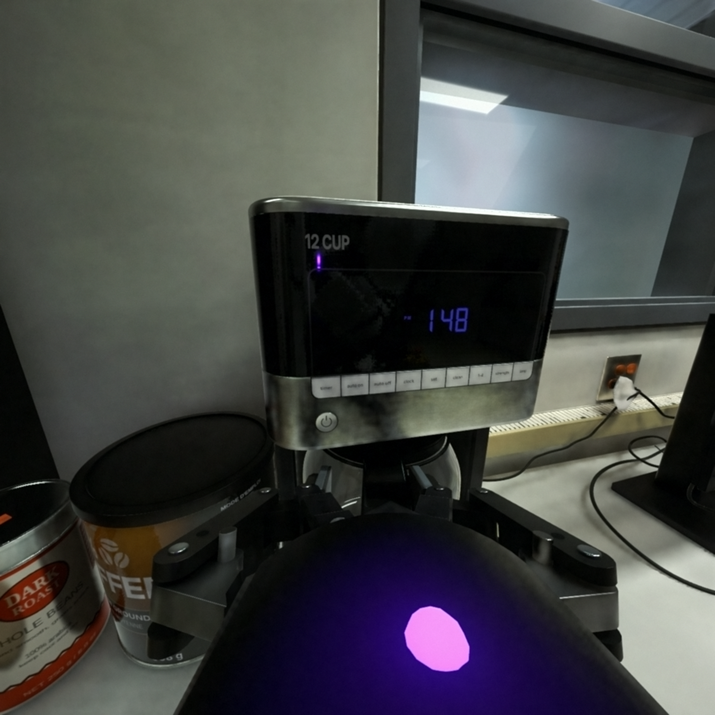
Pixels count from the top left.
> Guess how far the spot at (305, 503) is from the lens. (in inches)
around 4.1 inches
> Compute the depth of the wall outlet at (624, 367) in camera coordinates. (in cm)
around 71.9 centimetres
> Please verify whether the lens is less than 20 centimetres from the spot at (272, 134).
nope
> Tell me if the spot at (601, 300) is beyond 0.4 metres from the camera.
yep
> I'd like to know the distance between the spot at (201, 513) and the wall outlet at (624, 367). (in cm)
around 97.7 centimetres
